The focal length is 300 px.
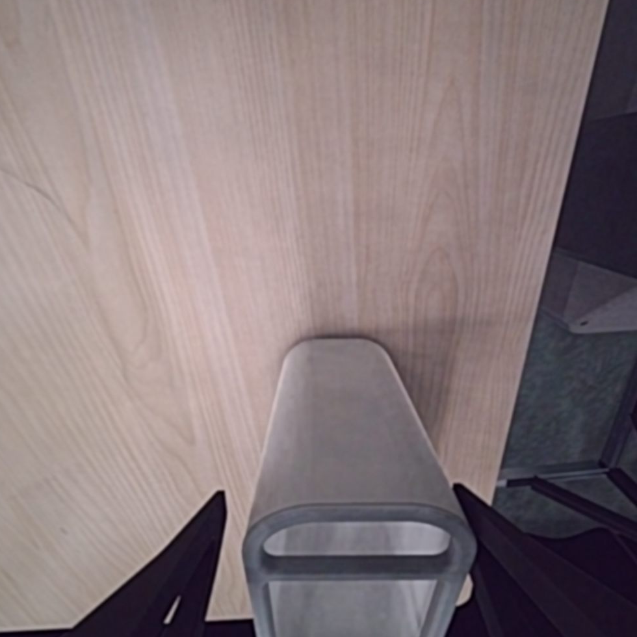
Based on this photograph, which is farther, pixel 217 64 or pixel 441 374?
pixel 441 374

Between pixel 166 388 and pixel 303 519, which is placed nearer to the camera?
pixel 303 519

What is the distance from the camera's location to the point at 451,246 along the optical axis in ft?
0.555

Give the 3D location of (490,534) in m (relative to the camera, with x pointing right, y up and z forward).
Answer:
(0.053, -0.066, 0.094)

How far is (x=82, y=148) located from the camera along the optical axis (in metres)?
0.145

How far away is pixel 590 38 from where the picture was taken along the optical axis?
13.1 cm

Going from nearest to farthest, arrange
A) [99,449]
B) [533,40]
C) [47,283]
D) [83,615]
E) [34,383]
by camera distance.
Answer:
[533,40] < [47,283] < [34,383] < [99,449] < [83,615]

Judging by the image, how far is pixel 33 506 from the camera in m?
0.263

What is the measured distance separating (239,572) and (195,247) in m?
0.337

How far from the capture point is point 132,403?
0.705 feet

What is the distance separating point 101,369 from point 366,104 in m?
0.226

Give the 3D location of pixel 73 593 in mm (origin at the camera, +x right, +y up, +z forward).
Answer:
(-269, -302, 329)

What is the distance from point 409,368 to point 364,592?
144mm

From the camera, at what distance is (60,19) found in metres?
0.124

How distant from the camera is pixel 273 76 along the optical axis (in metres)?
0.134

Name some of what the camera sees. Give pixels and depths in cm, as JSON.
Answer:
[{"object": "toothbrush holder", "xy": [330, 452], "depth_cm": 10.9}]

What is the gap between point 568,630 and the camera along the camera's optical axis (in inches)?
2.65

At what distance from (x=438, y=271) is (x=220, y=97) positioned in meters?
0.143
